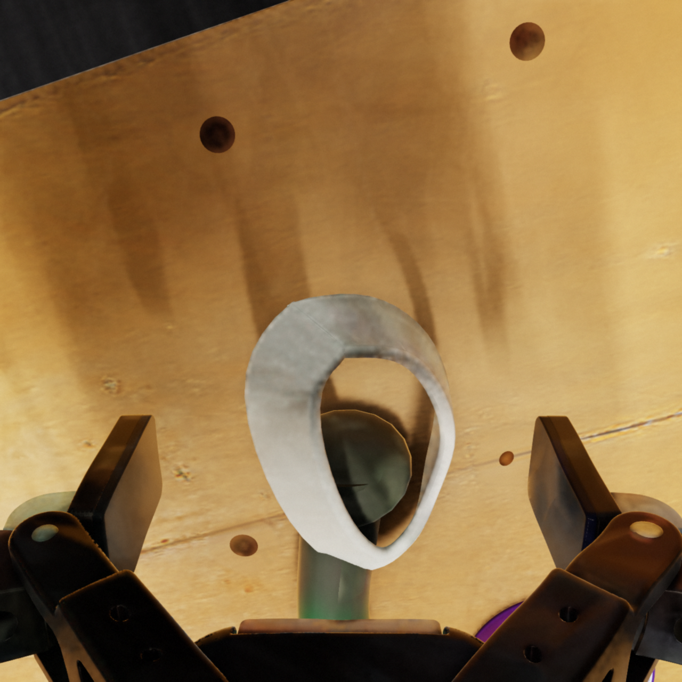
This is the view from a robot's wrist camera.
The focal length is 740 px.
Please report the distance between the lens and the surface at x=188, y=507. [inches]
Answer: 9.4
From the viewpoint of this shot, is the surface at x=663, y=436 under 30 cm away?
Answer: Yes.
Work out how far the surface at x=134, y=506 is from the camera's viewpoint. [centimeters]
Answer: 15.0
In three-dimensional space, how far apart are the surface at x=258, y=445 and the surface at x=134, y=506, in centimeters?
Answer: 3.5
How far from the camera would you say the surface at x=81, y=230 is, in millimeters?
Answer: 200
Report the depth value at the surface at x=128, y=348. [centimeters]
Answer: 21.5
